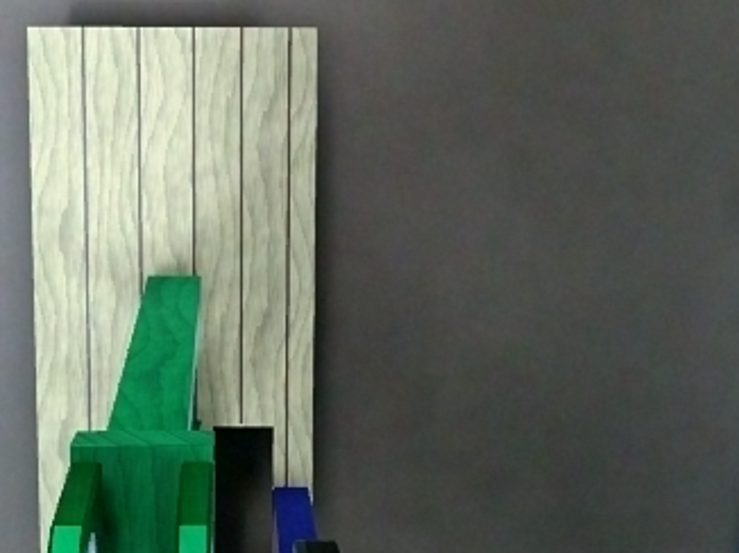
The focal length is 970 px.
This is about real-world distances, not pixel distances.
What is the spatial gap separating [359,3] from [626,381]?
0.153 m

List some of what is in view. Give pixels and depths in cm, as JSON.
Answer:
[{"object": "wooden platform", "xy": [146, 200], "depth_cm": 28.1}]

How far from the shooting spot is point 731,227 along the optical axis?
13.16 inches

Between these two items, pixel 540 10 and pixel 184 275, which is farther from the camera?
pixel 540 10

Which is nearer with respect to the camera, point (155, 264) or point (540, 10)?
point (155, 264)

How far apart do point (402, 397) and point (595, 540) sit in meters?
0.084

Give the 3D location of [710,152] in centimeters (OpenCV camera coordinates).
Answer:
(10.9, -4.0, 32.9)

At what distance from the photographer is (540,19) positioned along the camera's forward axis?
313mm

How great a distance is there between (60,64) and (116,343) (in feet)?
0.277

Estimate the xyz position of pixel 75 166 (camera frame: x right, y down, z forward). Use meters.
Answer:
(-0.086, -0.032, 0.276)

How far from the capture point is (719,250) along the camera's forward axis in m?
0.335

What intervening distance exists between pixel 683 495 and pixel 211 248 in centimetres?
18.3

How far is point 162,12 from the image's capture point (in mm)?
295

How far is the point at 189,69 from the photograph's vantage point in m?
0.276

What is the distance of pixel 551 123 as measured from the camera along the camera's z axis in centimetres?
31.9

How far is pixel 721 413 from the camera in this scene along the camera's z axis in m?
0.346

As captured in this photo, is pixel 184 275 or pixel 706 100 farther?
pixel 706 100

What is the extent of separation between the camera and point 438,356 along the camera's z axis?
32.8cm
